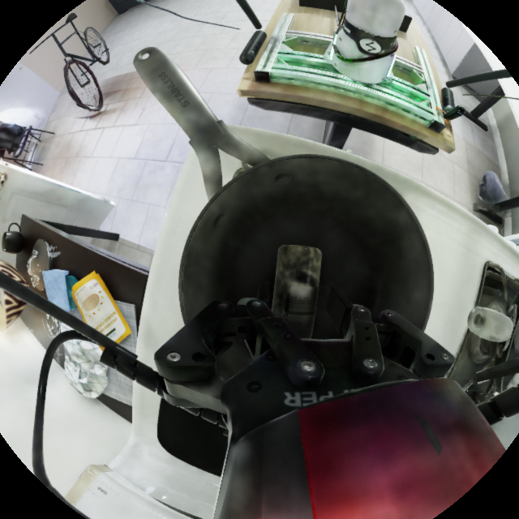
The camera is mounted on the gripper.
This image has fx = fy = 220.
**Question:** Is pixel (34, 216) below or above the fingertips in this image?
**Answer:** above

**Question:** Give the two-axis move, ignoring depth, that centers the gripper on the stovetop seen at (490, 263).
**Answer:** 316 millimeters right, 16 millimeters up

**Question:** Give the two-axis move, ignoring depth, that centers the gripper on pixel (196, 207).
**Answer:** 110 millimeters left, 68 millimeters up

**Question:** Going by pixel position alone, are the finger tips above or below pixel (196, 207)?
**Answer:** below

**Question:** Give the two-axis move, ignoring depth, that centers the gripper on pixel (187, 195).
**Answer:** 120 millimeters left, 84 millimeters up

